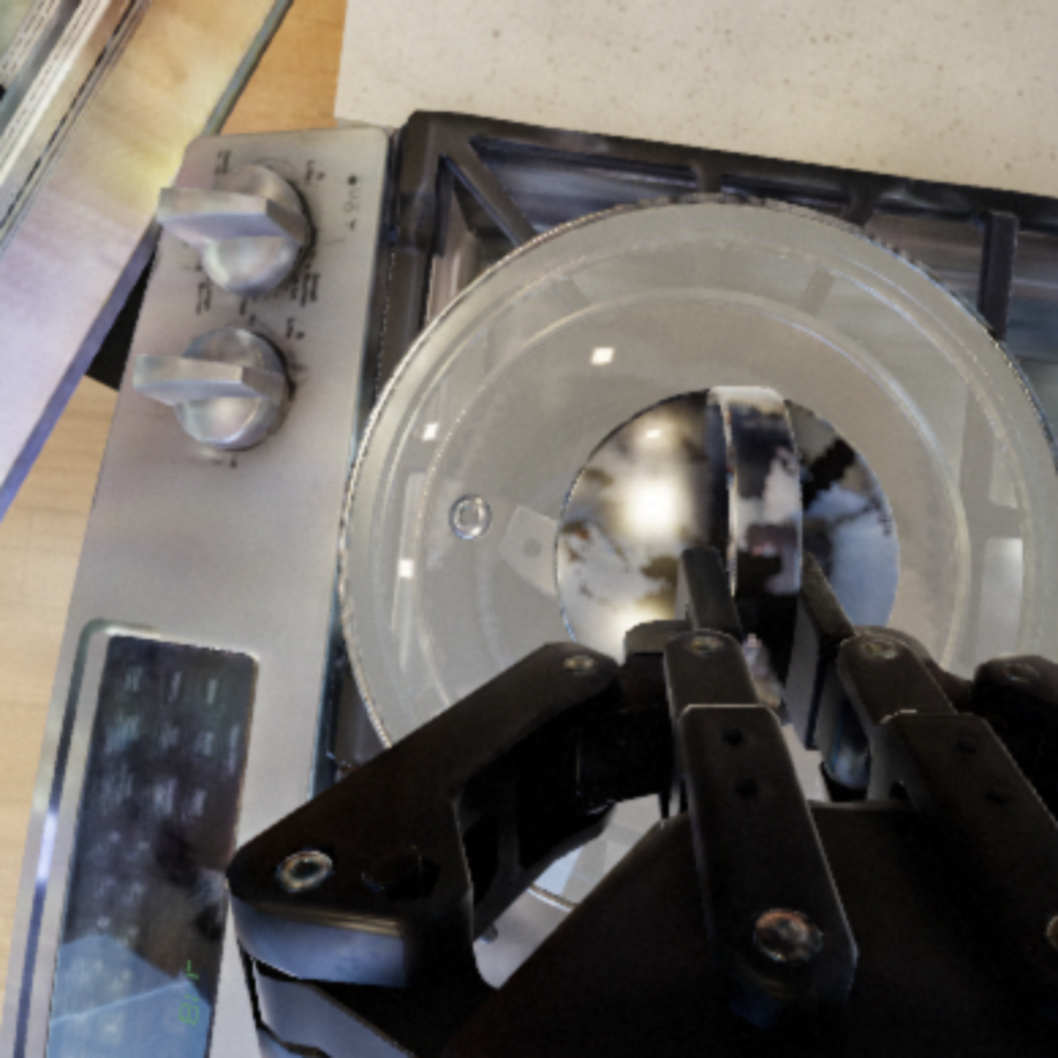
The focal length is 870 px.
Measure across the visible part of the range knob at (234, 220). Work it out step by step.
Real size ≈ 5.0 cm
Endpoints: (198, 255), (279, 179)
Size in the image = √((279 − 198)² + (255 − 179)²) = 111 px
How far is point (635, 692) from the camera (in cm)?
12.5
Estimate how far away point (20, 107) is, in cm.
51.2
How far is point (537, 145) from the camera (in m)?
0.366
